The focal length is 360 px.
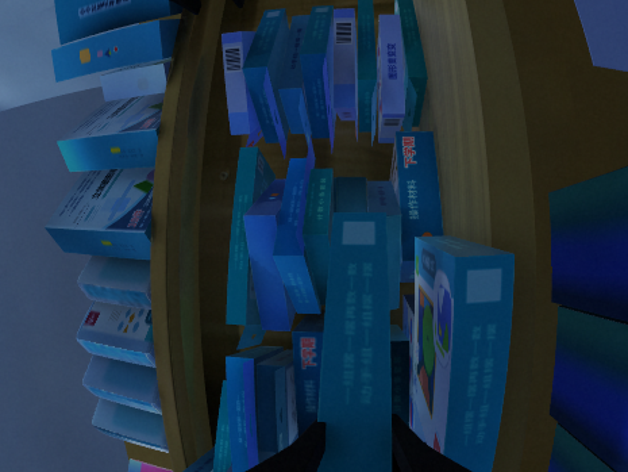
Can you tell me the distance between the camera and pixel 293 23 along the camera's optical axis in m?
0.389

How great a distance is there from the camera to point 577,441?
10.57 inches

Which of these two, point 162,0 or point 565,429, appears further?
point 162,0

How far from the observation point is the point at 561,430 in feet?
1.003

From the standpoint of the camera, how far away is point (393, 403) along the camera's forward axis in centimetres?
30.7

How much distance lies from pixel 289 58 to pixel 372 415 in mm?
363

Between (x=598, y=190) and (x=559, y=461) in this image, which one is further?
(x=559, y=461)

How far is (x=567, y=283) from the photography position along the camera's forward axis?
1.061 feet

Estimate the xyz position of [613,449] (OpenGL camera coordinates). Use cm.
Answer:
(25.6, -20.6, -20.5)

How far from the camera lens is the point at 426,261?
7.91 inches

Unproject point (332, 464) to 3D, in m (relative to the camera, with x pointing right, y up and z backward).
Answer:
(0.004, -0.079, -0.108)

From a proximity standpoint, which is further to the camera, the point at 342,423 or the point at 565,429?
the point at 565,429

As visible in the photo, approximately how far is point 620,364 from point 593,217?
0.472 ft

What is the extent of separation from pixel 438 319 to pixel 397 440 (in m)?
0.079

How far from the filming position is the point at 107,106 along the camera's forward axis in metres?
0.514

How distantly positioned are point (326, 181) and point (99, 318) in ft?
1.223

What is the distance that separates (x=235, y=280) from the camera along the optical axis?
12.68 inches

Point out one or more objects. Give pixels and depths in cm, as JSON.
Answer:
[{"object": "slim teal box", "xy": [254, 164], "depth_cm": 34.4}]
